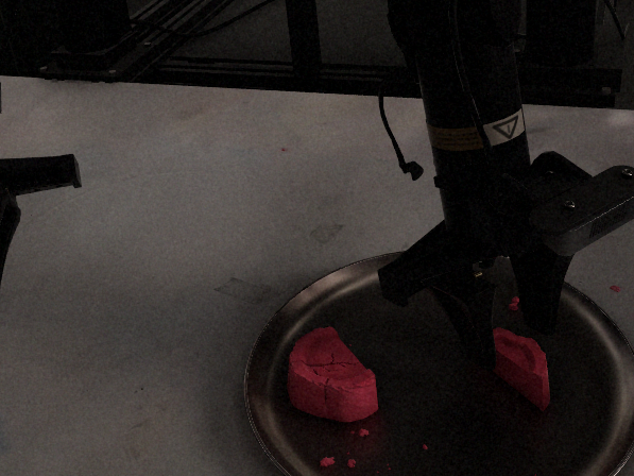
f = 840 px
Question: The spot at pixel (x=203, y=126) from the pink dough at (x=524, y=353), distance? Answer in centimeters.
Answer: Just about 50.1 cm.

Question: Does the pink dough at (x=524, y=353) lie farther from the camera than the spot at pixel (x=203, y=126)? Write 1 for yes and 0 for no.
Answer: 0

Question: Estimate how far from the lens the spot at pixel (x=575, y=313) is. Answer in centimeters.
Answer: Roughly 61.3 cm from the viewpoint.

Question: Which is closer to the camera if you compare the spot at pixel (x=292, y=321) and the spot at pixel (x=615, y=432)?
Answer: Closer: the spot at pixel (x=615, y=432)

Question: How far does the camera sit from the spot at pixel (x=206, y=302)? Answer in centimeters.
Answer: The depth is 67.6 cm.

